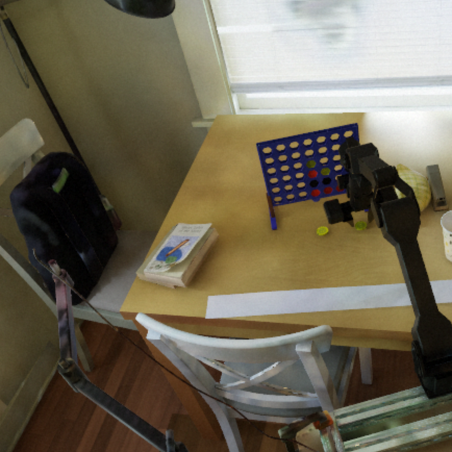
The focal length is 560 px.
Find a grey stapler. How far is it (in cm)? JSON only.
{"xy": [440, 199], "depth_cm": 149.0}
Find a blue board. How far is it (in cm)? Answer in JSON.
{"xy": [305, 158], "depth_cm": 144.3}
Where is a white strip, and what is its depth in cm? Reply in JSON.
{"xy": [340, 301], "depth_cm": 135.8}
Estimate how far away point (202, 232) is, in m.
1.48
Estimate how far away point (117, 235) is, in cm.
196.4
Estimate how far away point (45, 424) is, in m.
2.15
